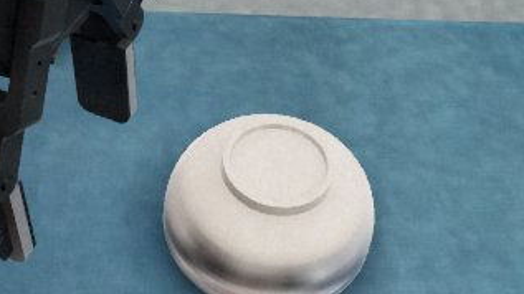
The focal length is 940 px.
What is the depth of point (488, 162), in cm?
56.7
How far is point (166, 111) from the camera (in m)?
0.577
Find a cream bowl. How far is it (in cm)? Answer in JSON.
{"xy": [258, 174], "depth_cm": 48.2}
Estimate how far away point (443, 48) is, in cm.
63.0
